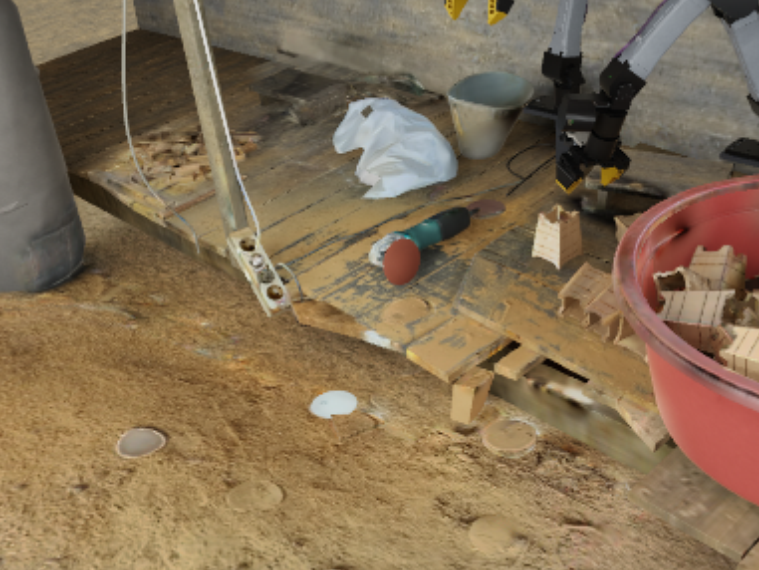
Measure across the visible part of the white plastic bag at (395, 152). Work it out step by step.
Physical span ≈ 27.1 cm
Edges: (377, 97), (408, 191)
Apparent span = √((408 - 377)² + (191 - 97)²) = 99 px
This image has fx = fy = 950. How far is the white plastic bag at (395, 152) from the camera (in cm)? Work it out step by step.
Distance from the camera = focal length · physical span / apparent span = 950 · 27.1 / 99 = 260.1 cm
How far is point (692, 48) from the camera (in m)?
2.35
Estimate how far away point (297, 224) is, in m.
2.47
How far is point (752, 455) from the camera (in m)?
1.38
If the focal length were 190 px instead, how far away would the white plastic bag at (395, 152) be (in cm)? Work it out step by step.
Distance from the camera = focal length · physical span / apparent span = 190 · 27.1 / 99 = 52.0 cm
